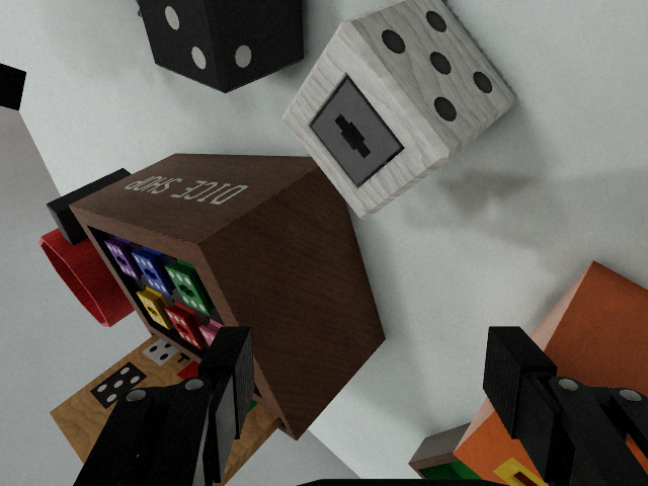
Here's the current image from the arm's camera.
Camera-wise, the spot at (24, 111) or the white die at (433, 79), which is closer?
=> the white die at (433, 79)
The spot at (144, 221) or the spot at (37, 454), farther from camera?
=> the spot at (37, 454)
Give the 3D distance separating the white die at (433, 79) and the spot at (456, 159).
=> 54 millimetres
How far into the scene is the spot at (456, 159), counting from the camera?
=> 172 millimetres
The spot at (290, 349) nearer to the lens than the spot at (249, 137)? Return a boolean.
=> true
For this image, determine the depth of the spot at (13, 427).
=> 475 millimetres
